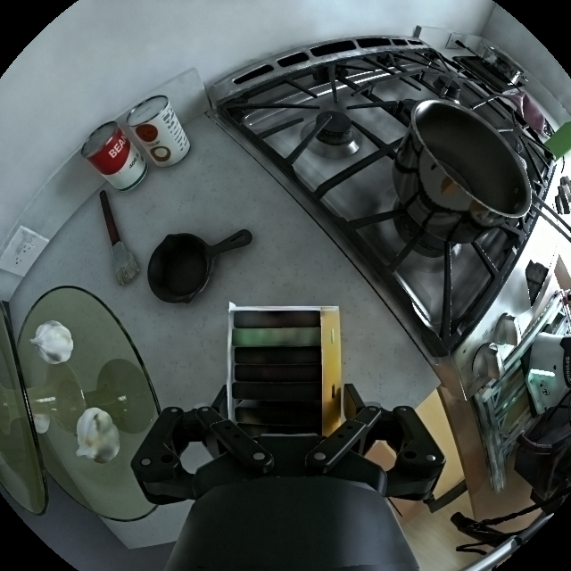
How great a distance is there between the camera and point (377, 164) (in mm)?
374

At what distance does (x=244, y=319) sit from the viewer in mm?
177

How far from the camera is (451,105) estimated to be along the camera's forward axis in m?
0.195

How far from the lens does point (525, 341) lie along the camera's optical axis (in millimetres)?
380

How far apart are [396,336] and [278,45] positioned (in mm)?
599

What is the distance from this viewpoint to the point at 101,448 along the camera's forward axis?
13.6 cm

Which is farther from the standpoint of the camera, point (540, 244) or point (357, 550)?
point (540, 244)

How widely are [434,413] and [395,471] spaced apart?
138.3 centimetres

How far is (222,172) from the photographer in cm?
34.6

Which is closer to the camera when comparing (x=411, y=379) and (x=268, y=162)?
(x=411, y=379)

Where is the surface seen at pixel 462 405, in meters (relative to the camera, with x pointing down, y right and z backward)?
(0.268, 0.396, -0.395)

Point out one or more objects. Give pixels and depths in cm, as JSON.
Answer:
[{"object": "food can", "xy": [156, 123], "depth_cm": 26.3}, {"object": "small black pan", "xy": [181, 282], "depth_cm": 30.5}, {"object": "steel pot", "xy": [474, 194], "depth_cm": 26.7}, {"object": "orange box", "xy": [330, 414], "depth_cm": 15.3}]

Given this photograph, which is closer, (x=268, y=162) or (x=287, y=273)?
(x=287, y=273)

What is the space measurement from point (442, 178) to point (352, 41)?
505mm

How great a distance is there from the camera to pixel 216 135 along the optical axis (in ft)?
1.205

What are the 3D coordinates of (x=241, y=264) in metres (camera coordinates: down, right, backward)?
(-0.027, -0.057, -0.311)

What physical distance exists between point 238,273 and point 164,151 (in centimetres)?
24.2

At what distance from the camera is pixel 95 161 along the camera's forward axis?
0.837 feet
